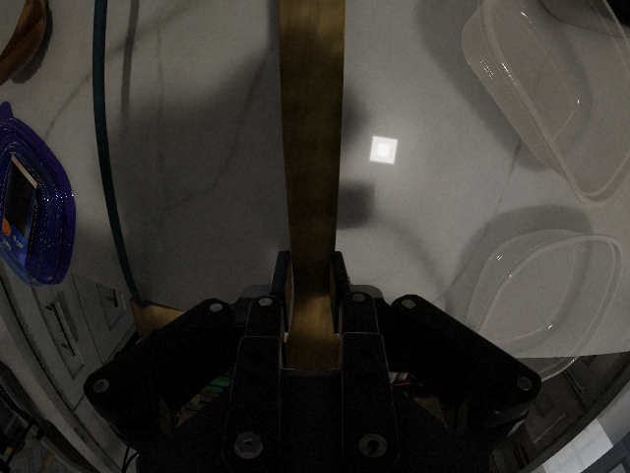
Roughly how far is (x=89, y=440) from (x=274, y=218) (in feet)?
2.978

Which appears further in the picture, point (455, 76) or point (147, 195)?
point (147, 195)

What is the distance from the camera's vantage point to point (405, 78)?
0.523ft

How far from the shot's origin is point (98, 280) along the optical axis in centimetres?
23.2

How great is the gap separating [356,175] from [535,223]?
6.24 inches

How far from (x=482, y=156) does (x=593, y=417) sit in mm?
814

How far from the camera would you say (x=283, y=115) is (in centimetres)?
11.2

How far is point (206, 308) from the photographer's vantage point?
0.095 meters

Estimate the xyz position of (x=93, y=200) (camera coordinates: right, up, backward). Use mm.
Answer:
(-189, 31, -198)

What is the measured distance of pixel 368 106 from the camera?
168 mm

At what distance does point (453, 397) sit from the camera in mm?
78

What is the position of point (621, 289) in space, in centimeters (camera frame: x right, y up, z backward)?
(39.4, -6.8, -22.2)

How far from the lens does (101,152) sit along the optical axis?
0.457 feet

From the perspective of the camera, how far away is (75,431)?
0.459 m

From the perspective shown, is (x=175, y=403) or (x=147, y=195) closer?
(x=175, y=403)

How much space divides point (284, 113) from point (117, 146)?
155 millimetres
